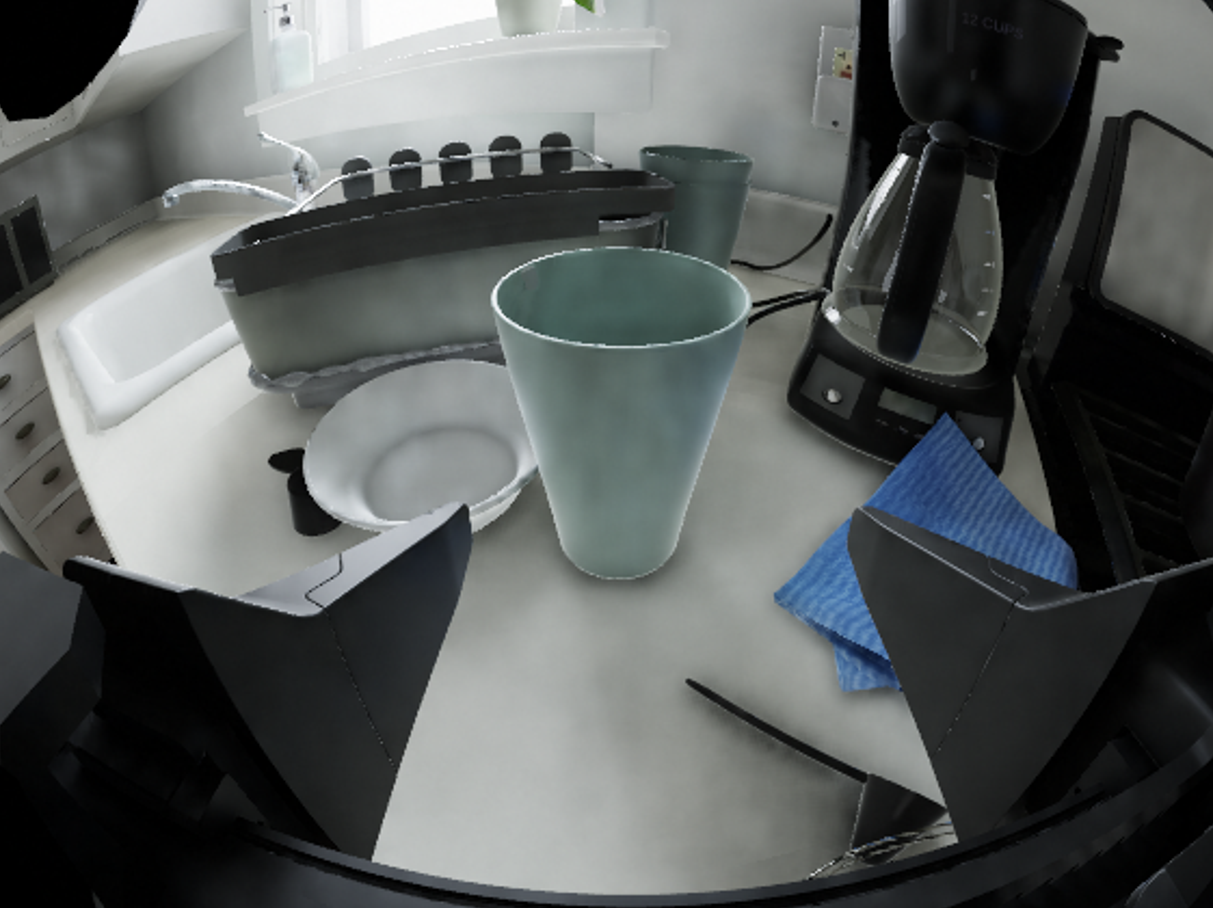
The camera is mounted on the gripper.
Q: Please determine how far apart the light green cup seen at <658, 338> and the grate seen at <1092, 424> are. Tell me briefly.
A: I get 350 millimetres.
Q: check: width of the light green cup seen at <658, 338> < 37 millimetres? True or false?
A: false
Q: Measure longest side of the light green cup seen at <658, 338>. Tell me briefly.
A: 115 millimetres end to end.
Q: Which is farther out, the grate or the glass coffee carafe? Tell me briefly.
A: The grate, by depth.
Q: From the camera's point of view, is the light green cup seen at <658, 338> or the dish rack seen at <548, 208> farther away? Tell me briefly.
A: The more distant is the dish rack.
